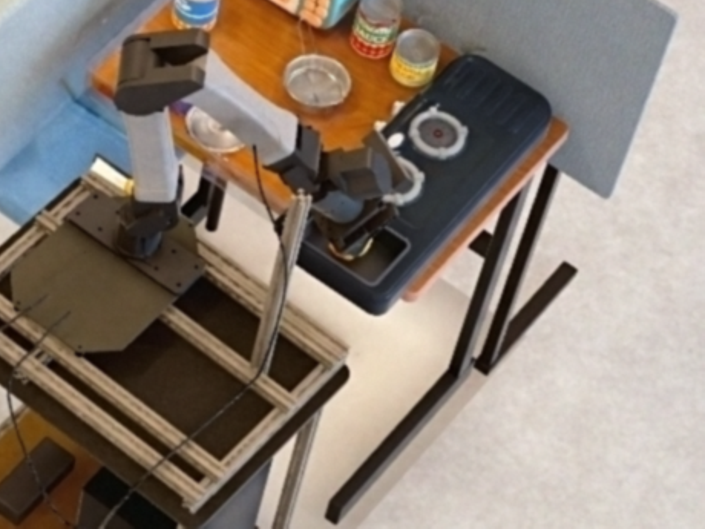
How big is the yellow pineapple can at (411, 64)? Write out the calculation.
True span ≈ 8.5 cm
Edges: (406, 85), (422, 30)
Span in pixels = √((422 − 406)² + (85 − 30)²) = 57 px
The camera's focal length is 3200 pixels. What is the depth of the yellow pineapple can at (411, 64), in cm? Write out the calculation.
Depth = focal length × true span ÷ span in pixels = 3200 × 8.5 ÷ 57 = 477.2 cm
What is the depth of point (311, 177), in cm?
426.3
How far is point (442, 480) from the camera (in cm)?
514.6
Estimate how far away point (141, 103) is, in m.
4.157
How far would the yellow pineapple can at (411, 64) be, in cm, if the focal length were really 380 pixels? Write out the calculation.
Depth = focal length × true span ÷ span in pixels = 380 × 8.5 ÷ 57 = 56.7 cm
